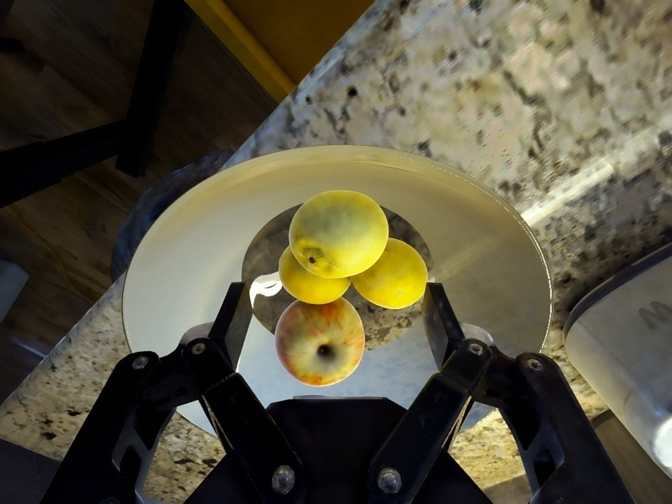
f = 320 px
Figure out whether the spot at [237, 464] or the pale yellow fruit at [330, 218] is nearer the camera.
the spot at [237, 464]
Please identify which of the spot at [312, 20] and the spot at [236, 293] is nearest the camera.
the spot at [236, 293]
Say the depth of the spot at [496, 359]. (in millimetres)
118 millimeters
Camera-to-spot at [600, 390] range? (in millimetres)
290 millimeters
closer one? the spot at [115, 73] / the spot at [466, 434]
the spot at [466, 434]
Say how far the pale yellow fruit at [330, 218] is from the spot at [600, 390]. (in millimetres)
299 millimeters
